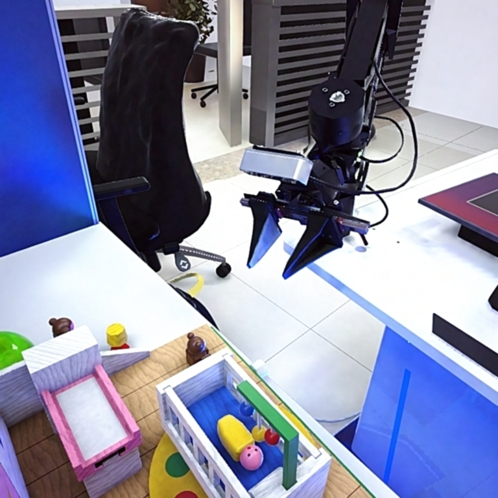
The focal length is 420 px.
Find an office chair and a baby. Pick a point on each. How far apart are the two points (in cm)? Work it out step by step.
Office chair: pixel (144, 107), depth ≈ 121.1 cm
Baby: pixel (250, 460), depth ≈ 28.2 cm
Gap across the image ≈ 62.8 cm
Depth gap = 121.1 − 28.2 = 92.9 cm
Straight-line distance = √(gap across the image² + depth gap²) = √(62.8² + 92.9²) = 112.1 cm
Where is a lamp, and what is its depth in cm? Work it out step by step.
Pixel: (117, 341)
Edges: (106, 338), (127, 335)
Size in the image = √((127 − 106)² + (338 − 335)²) = 21 px
True size ≈ 2.3 cm
Depth = focal length × true size / size in the image = 420 × 2.3 / 21 = 46.0 cm
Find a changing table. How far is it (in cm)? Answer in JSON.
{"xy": [98, 421], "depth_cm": 30.5}
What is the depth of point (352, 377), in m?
1.382
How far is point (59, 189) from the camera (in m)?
0.657
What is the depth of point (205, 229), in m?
2.124
